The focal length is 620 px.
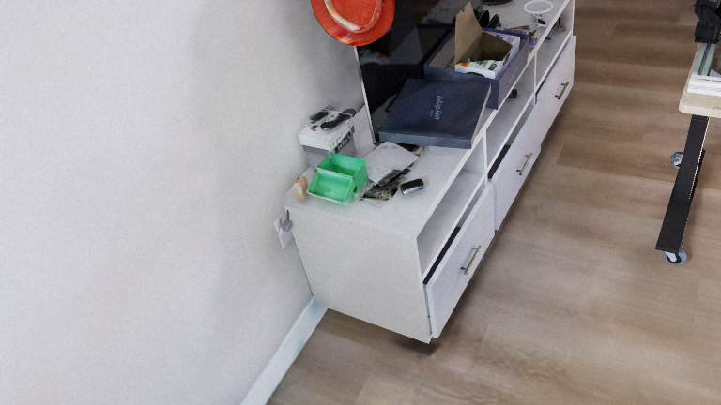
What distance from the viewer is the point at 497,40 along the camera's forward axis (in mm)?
2193

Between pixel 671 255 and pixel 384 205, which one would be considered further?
pixel 671 255

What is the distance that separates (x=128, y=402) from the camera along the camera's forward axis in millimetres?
1491

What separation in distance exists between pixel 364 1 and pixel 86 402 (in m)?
1.166

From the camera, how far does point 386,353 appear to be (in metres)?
2.122

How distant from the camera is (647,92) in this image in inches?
117.90

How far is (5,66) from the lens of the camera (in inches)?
41.99

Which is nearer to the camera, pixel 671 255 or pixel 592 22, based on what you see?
pixel 671 255

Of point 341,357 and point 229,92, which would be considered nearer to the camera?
point 229,92

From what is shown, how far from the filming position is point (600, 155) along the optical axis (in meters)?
2.708

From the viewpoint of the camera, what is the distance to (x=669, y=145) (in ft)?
8.793

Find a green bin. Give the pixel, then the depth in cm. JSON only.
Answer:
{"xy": [334, 179], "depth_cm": 184.5}

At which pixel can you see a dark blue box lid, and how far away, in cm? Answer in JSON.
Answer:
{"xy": [448, 111], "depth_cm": 184.7}

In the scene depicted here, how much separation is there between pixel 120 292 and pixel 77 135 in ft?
1.258

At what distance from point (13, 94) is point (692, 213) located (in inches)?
90.17

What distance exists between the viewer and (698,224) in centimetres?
232.4

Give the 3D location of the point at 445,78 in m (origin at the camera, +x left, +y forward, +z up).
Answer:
(-0.287, 2.091, 0.421)

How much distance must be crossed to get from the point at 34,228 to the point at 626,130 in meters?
2.475

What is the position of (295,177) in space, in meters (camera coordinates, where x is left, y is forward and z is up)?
(0.206, 1.954, 0.079)
